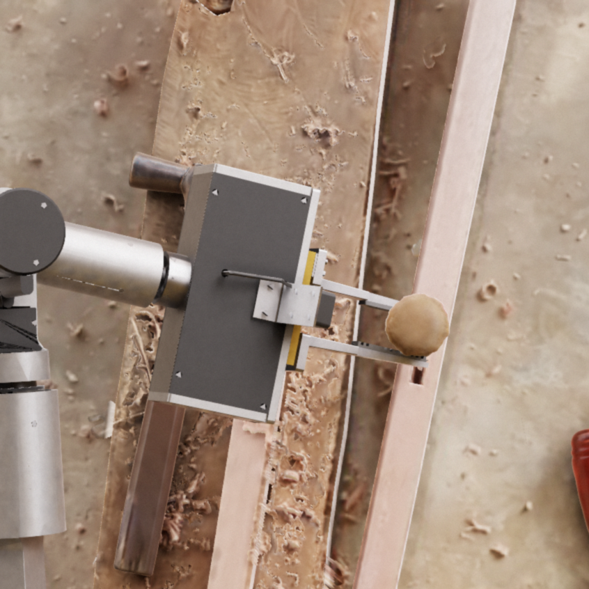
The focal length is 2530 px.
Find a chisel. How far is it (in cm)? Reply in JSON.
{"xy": [420, 322], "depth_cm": 165.6}
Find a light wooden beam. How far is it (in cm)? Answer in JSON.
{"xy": [230, 587], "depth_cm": 182.7}
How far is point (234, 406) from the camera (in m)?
1.674
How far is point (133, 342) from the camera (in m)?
1.874
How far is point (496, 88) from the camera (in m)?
1.921
